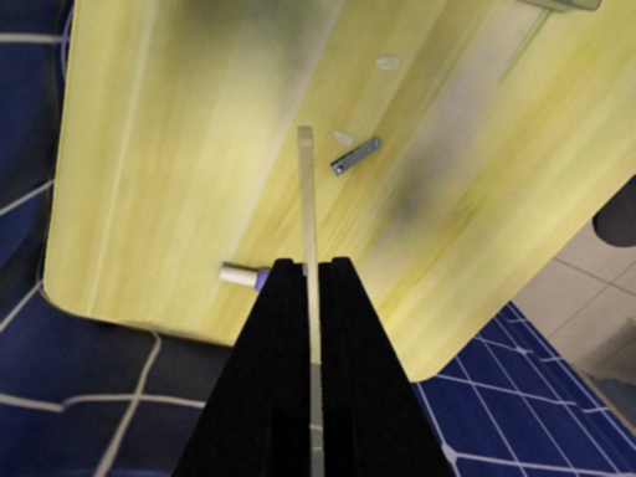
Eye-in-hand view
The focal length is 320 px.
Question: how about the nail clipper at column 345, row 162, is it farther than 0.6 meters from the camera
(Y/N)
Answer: N

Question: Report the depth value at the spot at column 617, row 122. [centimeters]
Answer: 36.2 centimeters

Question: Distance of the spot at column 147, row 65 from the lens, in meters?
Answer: 0.274 meters

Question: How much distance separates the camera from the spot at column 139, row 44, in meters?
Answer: 0.266 meters

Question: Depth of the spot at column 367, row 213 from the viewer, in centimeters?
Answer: 38.1 centimeters

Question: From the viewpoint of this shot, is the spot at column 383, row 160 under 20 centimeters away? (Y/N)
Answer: N

